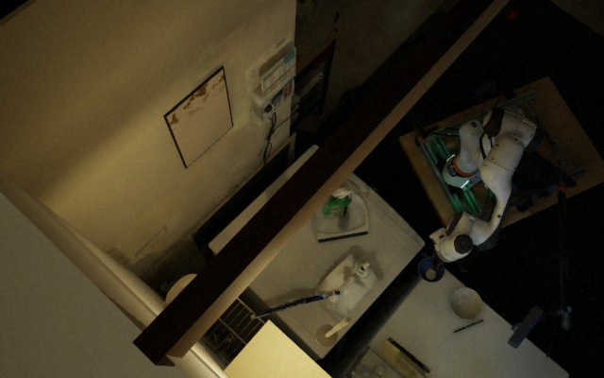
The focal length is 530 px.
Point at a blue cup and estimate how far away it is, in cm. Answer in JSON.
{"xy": [423, 266], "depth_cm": 224.2}
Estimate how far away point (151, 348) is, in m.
0.717
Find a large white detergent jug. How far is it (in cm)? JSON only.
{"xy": [359, 278], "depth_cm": 205.8}
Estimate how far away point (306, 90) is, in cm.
318.3
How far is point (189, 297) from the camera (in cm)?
74.1
